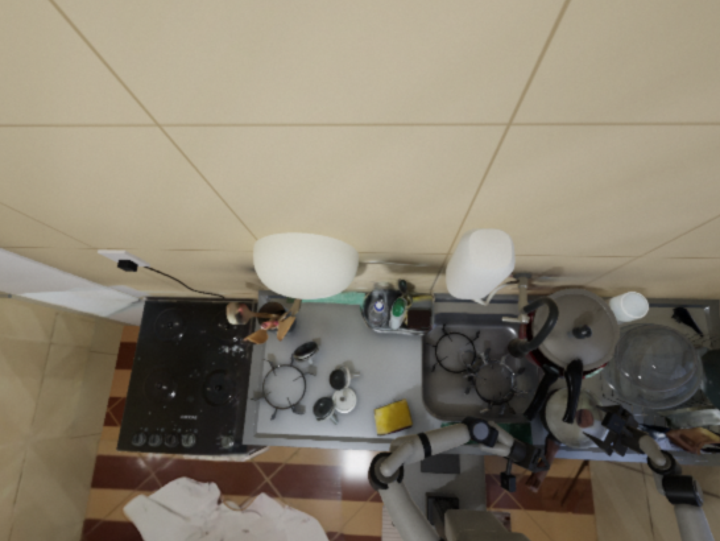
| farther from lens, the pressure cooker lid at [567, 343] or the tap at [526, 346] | the pressure cooker lid |
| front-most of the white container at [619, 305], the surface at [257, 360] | the white container at [619, 305] |
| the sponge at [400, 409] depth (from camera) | 1.22m |
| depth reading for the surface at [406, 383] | 1.27m |
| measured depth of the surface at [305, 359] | 1.24m |
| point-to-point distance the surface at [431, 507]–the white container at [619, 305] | 1.32m |
